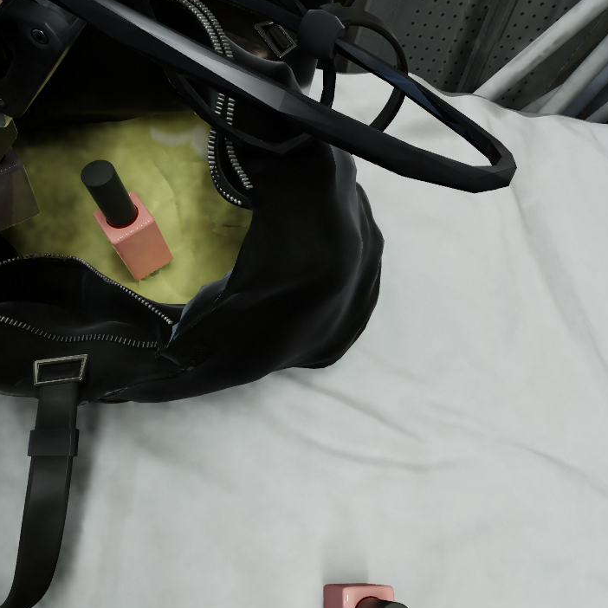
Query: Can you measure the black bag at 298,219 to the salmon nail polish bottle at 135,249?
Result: 4.8 in.
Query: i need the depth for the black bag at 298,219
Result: 8.9 in.
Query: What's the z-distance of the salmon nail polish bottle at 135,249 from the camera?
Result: 12.0 in.
